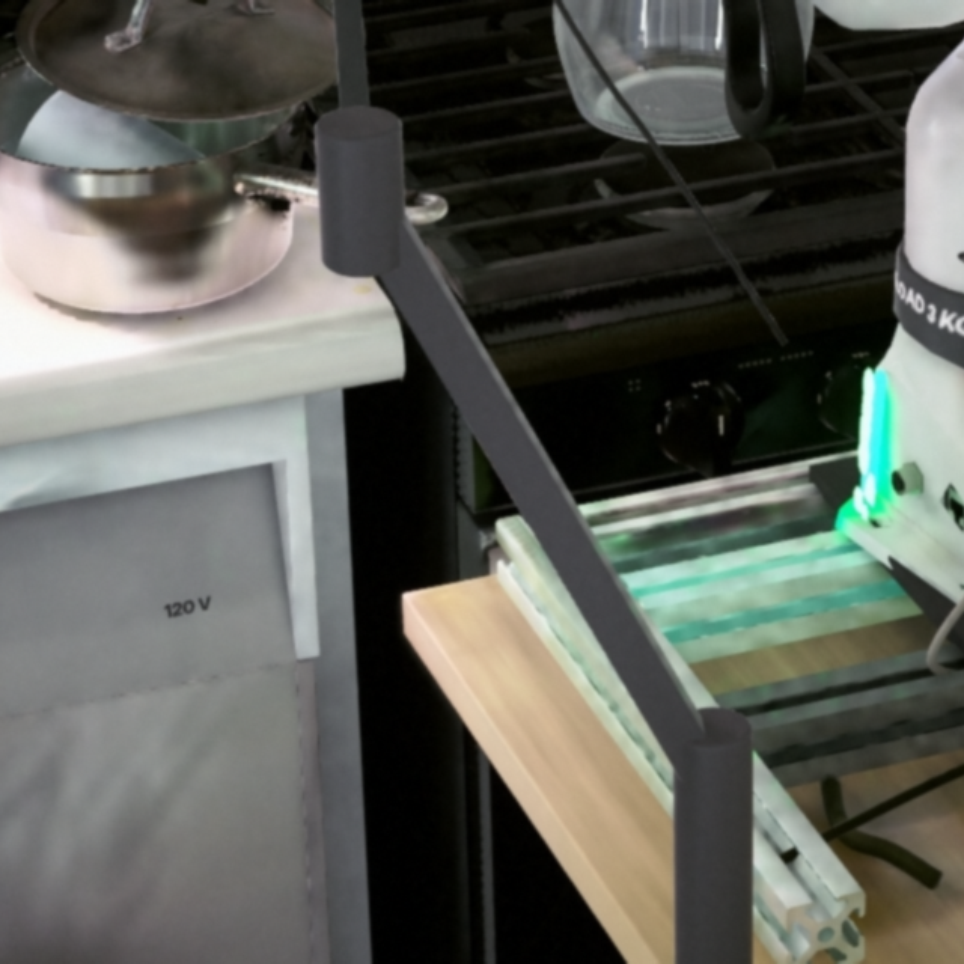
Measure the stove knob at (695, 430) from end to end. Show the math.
Actual size ≈ 5.3 cm
Endpoints: (685, 466), (711, 376)
Size in the image = sqrt((711 - 685)^2 + (466 - 376)^2) = 94 px
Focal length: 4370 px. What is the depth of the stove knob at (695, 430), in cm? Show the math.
Depth = focal length * actual size / size in the image = 4370 * 5.3 / 94 = 246.4 cm
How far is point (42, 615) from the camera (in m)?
2.460
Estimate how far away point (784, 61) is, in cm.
241.9
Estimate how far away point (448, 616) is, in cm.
223.5
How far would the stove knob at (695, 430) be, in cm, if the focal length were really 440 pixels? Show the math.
Depth = focal length * actual size / size in the image = 440 * 5.3 / 94 = 24.8 cm
